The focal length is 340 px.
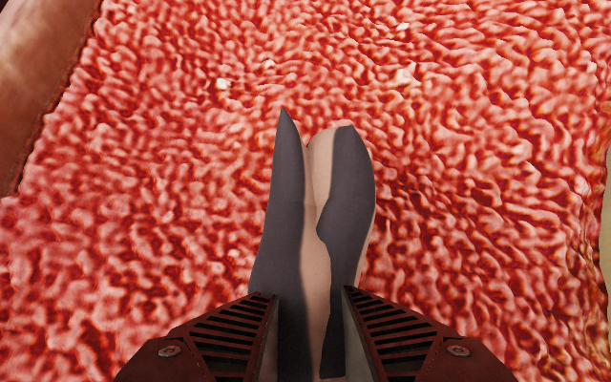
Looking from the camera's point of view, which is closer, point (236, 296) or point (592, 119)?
point (236, 296)

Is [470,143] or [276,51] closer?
[470,143]

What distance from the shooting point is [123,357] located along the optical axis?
0.583 ft

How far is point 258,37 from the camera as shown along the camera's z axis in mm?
284

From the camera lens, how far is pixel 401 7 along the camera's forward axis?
0.29 m

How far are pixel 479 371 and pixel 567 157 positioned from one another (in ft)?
0.71

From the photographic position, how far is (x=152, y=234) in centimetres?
21.3

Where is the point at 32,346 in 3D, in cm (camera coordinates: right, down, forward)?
(-14.9, 8.5, 18.3)

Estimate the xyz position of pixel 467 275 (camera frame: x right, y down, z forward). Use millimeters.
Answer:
(94, 49, 194)

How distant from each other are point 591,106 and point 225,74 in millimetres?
263

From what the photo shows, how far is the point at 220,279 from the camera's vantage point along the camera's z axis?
19.6 centimetres

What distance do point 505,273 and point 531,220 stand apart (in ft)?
0.14

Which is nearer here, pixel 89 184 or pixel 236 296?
pixel 236 296

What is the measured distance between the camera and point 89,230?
20.7cm

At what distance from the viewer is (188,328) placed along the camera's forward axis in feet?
0.29

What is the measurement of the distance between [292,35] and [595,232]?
257 mm

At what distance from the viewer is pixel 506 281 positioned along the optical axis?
0.20 m

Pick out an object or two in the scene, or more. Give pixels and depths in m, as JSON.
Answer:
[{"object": "wavy striped strip", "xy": [335, 221], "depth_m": 0.135}]
